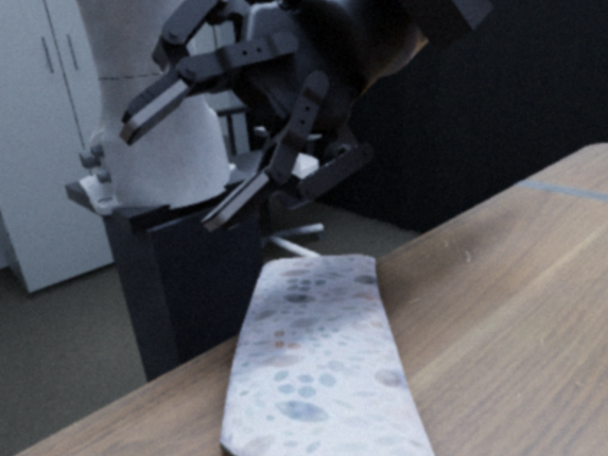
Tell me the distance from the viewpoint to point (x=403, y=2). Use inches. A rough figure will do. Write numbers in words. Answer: ten inches
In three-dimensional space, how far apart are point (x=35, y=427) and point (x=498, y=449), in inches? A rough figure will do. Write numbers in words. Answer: sixty-four inches
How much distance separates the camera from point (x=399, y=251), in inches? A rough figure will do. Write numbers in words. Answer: seventeen inches
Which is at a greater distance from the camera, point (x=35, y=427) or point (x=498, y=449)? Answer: point (x=35, y=427)
